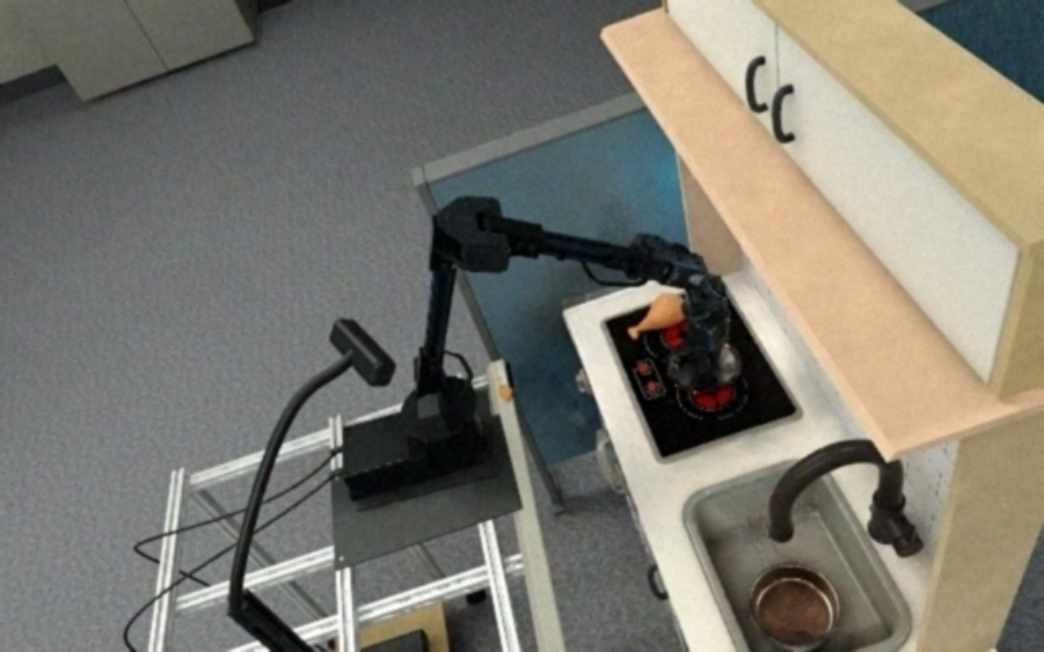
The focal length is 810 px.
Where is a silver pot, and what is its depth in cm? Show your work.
Location: (800, 590)
Edges: (752, 618), (801, 564)
Apparent size = √((801 − 752)² + (618 − 564)²) = 73 px
Physical size ≈ 8.6 cm
Distance from the camera = focal length × physical size ÷ apparent size = 810 × 8.6 ÷ 73 = 95.4 cm
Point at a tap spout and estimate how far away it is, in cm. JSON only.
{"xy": [822, 457], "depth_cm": 77.0}
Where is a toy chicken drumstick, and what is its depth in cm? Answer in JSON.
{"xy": [666, 313], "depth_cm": 115.5}
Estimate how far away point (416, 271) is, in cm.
246.8
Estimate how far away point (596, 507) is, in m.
1.752
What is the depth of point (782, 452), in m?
1.001
